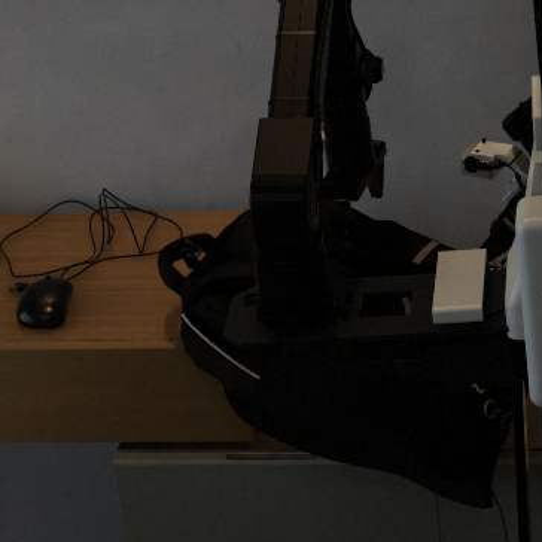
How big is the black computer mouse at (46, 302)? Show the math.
Physical size ≈ 6.8 cm
Edges: (17, 302), (71, 302)
Apparent size = 71 - 17 = 54 px
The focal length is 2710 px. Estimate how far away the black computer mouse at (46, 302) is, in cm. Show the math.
Distance = focal length * physical size / apparent size = 2710 * 6.8 / 54 = 341.3 cm
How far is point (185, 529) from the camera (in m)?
3.54
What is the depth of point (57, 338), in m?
3.45
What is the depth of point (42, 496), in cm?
399.4
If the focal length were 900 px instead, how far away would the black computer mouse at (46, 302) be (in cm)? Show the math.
Distance = focal length * physical size / apparent size = 900 * 6.8 / 54 = 113.3 cm
